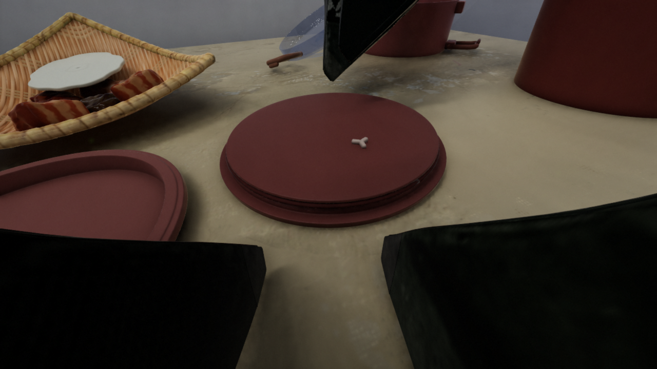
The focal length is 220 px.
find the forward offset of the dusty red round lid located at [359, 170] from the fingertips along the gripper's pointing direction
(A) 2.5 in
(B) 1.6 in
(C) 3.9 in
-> B
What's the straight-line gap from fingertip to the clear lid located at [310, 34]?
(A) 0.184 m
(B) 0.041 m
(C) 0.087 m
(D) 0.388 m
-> D
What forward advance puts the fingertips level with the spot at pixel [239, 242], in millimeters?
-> 13 mm
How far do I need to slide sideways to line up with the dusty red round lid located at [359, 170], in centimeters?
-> 1.6 cm to the right
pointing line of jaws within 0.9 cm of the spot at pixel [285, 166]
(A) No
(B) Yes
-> A
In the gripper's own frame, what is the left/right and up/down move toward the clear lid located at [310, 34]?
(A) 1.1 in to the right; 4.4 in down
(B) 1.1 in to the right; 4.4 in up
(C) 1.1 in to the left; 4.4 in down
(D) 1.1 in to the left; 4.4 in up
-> D
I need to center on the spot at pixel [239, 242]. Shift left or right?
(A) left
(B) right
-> A
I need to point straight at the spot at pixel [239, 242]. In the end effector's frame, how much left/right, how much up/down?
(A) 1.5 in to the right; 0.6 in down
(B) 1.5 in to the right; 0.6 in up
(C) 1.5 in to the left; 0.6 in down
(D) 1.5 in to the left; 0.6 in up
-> C
